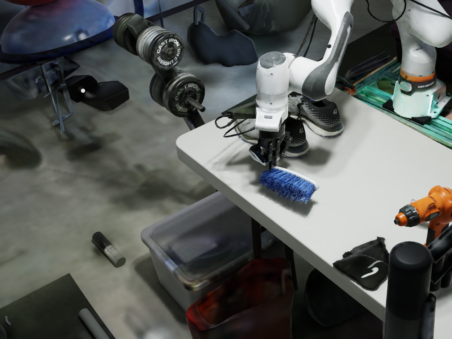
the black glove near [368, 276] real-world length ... 0.11 m
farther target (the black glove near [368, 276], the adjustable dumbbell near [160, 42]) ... the adjustable dumbbell
